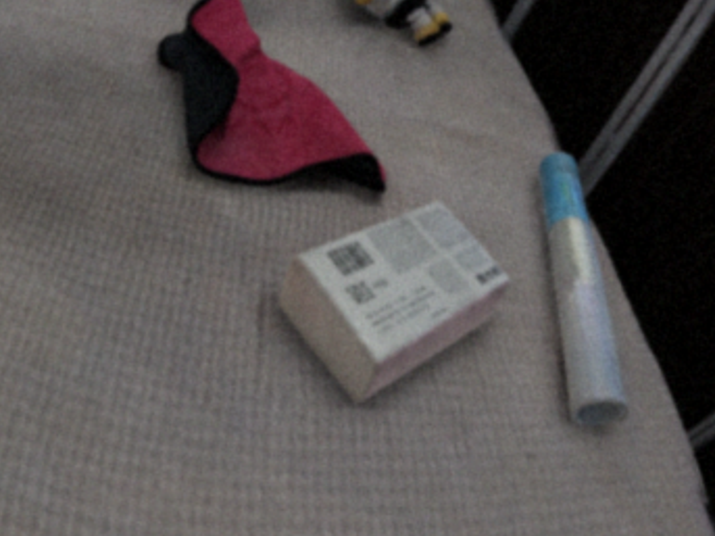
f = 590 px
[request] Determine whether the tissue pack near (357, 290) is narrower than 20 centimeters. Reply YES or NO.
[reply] YES
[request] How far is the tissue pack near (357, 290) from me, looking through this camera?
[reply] 36.2 centimeters
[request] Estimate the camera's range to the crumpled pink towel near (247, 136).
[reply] 48.8 centimeters
